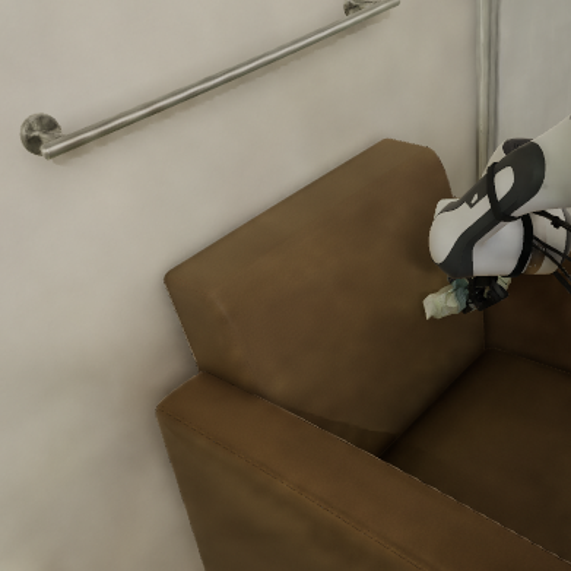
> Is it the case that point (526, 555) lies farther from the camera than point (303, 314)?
no
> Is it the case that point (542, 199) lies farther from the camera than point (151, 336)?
no
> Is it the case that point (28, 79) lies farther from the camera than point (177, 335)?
no
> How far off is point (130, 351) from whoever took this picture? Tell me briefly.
Somewhere near 1.062 m.
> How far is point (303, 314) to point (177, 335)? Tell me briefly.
Roughly 0.205 m.
